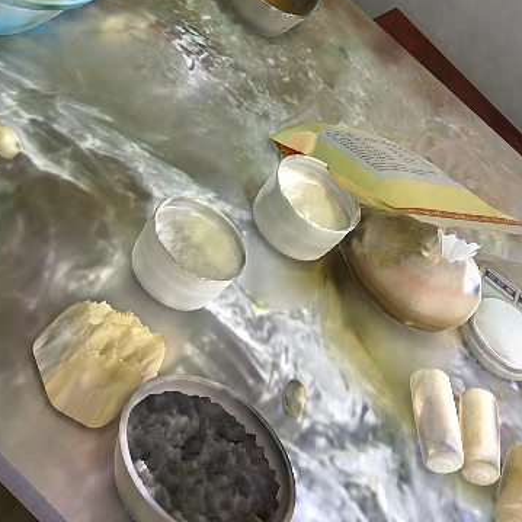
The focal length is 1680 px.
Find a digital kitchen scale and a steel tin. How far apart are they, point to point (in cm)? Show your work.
Digital kitchen scale: pixel (515, 346), depth ≈ 276.8 cm
Steel tin: pixel (201, 253), depth ≈ 245.5 cm
Gap in the image plane ≈ 55.6 cm
Depth gap = 276.8 - 245.5 = 31.3 cm
Distance = √(gap in the image plane² + depth gap²) = √(55.6² + 31.3²) = 63.8 cm
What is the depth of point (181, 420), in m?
2.249
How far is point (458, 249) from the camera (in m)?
2.643
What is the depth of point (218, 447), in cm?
225.3
